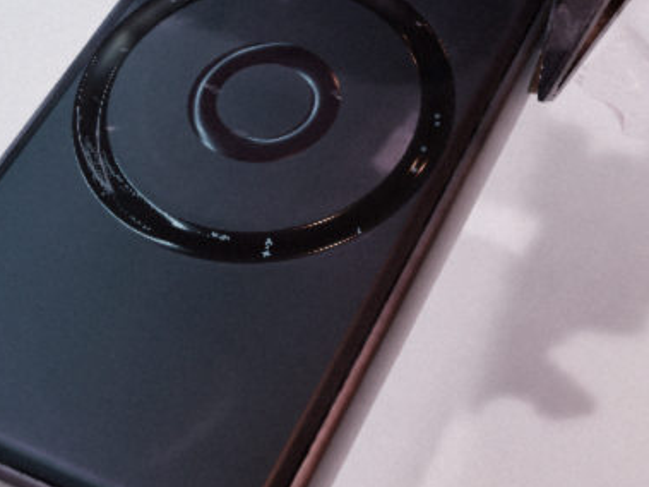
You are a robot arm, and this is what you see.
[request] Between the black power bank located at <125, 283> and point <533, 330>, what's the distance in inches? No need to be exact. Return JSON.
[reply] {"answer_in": 6}
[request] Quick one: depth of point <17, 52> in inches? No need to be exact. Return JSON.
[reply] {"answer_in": 16}
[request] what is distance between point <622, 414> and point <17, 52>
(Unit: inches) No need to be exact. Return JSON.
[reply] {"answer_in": 8}
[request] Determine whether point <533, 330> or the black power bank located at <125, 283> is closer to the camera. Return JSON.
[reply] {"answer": "black power bank located at <125, 283>"}
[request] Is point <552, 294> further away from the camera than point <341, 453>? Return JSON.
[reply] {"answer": true}
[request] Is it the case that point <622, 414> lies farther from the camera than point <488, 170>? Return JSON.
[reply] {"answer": true}
